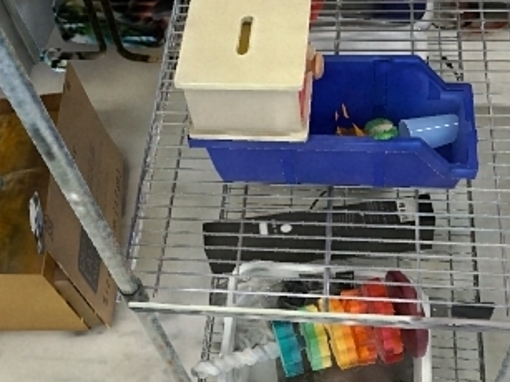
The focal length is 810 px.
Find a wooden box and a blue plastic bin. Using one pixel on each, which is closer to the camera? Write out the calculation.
Wooden box: at (231, 73), depth ≈ 91.7 cm
Blue plastic bin: at (303, 161), depth ≈ 104.3 cm
Depths: 91.7 < 104.3
Answer: wooden box
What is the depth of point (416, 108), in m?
1.103
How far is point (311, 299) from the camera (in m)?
1.500
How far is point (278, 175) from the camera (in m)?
1.087
